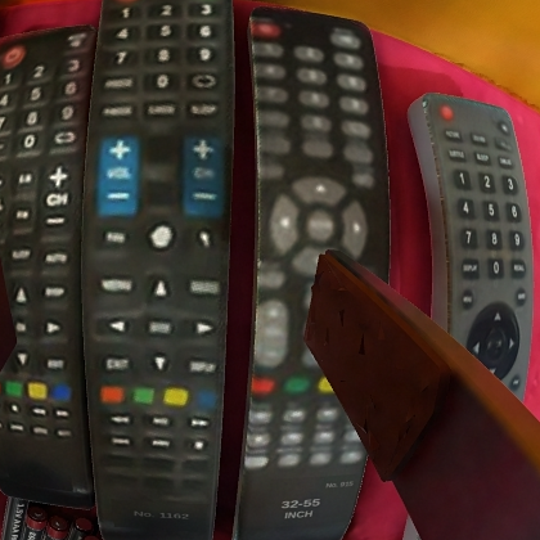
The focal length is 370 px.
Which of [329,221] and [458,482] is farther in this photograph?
[329,221]

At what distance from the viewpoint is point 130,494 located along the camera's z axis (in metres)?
0.101

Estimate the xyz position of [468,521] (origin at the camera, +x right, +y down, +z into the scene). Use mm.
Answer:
(26, 27, 33)

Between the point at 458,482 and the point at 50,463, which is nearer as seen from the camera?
the point at 458,482

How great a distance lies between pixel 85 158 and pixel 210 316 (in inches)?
2.41

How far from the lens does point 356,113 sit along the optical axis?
0.386 ft

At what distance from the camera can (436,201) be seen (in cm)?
12.4

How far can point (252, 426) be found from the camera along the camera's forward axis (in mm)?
111

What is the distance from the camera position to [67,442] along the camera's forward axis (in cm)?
9.7

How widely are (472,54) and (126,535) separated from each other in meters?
0.288

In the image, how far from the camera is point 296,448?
0.375ft

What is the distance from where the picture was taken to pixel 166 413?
0.103 metres

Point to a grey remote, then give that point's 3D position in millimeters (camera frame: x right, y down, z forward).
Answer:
(467,145), at (74, -48, 121)

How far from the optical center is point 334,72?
11.6 cm

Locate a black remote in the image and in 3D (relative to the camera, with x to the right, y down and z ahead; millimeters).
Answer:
(163, 252), at (-30, -5, 102)

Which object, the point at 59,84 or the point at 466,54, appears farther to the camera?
the point at 466,54

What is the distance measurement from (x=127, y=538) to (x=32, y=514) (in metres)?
0.046

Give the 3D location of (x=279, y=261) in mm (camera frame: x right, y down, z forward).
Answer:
(3, -3, 113)

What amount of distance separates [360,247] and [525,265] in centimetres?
7.5
